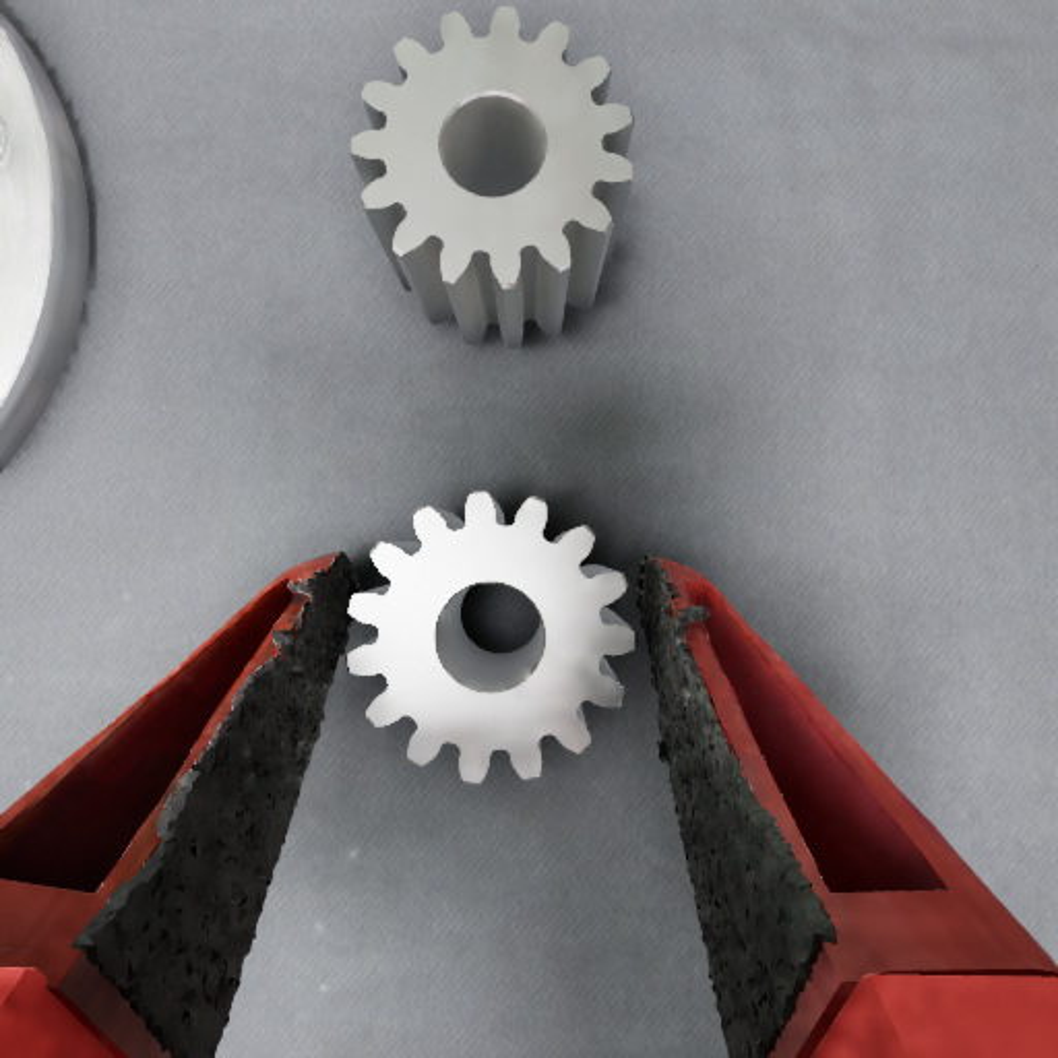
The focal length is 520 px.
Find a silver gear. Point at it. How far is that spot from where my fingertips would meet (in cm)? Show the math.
Where the fingertips would meet: at (498, 588), depth ≈ 9.4 cm
Silver gear: at (538, 145), depth ≈ 8.1 cm
Ahead = object depth - fingertip depth = 8.1 - 9.4 = -1.3 cm
Right of the fingertips ≈ 0.7 cm
Down from the fingertips ≈ -7.0 cm
Total distance = sqrt(ahead^2 + right^2 + down^2) = sqrt((-1.3)^2 + 0.7^2 + (-7.0)^2) = 7.2 cm
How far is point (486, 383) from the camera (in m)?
0.101
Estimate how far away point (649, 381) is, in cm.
10.1
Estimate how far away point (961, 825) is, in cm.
9.8
